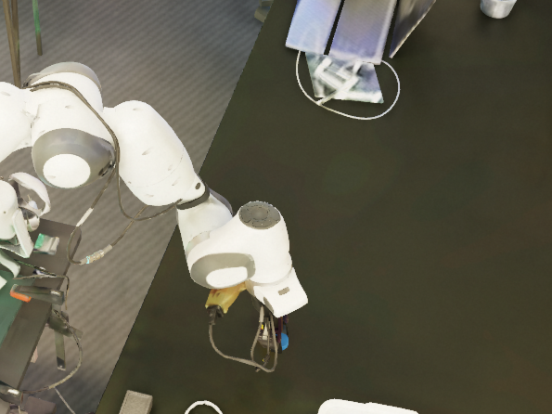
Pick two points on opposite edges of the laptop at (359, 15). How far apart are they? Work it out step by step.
True size: about 12.0 cm
Endpoints: (342, 10), (390, 24)
Apparent size = sqrt((390 - 342)^2 + (24 - 10)^2) = 50 px
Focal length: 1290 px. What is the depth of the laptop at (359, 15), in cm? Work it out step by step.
Distance from the camera = focal length * true size / apparent size = 1290 * 12.0 / 50 = 309.6 cm
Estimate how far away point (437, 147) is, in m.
2.883
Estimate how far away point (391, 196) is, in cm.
278.7
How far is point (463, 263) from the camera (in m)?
2.689
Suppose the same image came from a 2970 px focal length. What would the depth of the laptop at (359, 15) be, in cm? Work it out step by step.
Distance from the camera = focal length * true size / apparent size = 2970 * 12.0 / 50 = 712.8 cm
